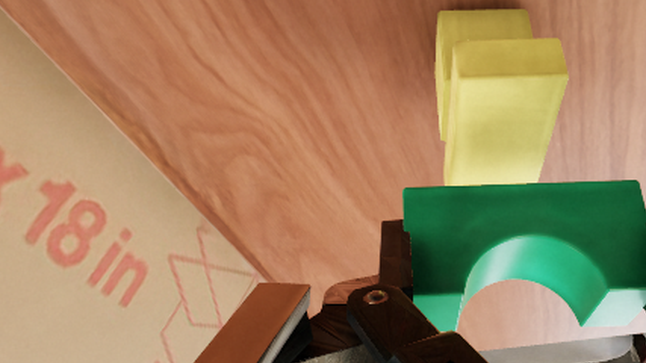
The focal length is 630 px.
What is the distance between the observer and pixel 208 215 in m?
0.304

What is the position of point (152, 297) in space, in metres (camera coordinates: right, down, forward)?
(-0.091, 0.063, 0.353)

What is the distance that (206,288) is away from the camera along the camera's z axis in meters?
0.390

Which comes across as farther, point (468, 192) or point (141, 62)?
point (141, 62)

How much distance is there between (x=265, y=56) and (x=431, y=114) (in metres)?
0.066

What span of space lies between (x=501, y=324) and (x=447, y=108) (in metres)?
0.263

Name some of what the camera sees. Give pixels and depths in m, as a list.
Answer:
- yellow block (504, 144): 0.178 m
- green arch block (513, 221): 0.150 m

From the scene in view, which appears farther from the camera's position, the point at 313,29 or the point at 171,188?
the point at 171,188

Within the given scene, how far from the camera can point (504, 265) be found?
0.532ft

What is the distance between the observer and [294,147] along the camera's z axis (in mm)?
258

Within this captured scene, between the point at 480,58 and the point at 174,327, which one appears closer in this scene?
the point at 480,58

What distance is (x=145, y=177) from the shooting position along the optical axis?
1.081 ft

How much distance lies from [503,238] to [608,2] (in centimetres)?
9.4

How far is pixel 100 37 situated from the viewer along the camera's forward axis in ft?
0.706

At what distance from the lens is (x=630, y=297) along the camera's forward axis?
5.59 inches

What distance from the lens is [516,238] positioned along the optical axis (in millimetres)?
149

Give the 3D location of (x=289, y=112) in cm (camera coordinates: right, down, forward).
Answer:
(-1.2, -2.6, 24.1)

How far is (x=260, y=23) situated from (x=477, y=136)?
0.260ft
